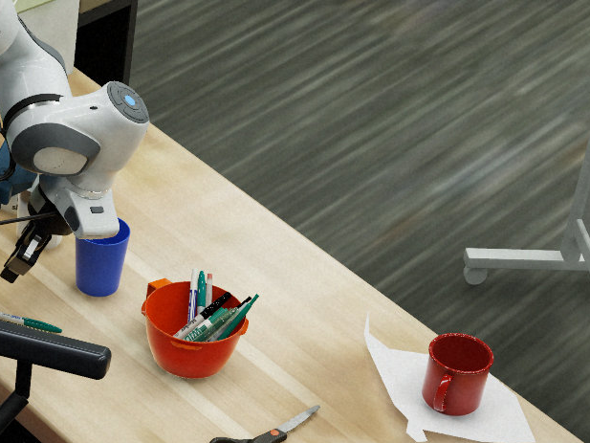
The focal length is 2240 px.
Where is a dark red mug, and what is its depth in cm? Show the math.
Pixel: (448, 373)
Opposite edges: (450, 416), (464, 334)
Span in the image = √((464 − 450)² + (416 − 334)²) = 83 px
Physical span ≈ 11.4 cm
Depth = focal length × physical span / span in the image = 2240 × 11.4 / 83 = 307.7 cm
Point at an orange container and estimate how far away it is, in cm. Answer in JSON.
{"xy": [165, 318], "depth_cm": 306.0}
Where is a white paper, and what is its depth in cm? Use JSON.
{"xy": [489, 421], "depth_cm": 300.9}
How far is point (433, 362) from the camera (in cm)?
297.5
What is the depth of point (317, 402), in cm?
300.2
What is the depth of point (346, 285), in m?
3.225
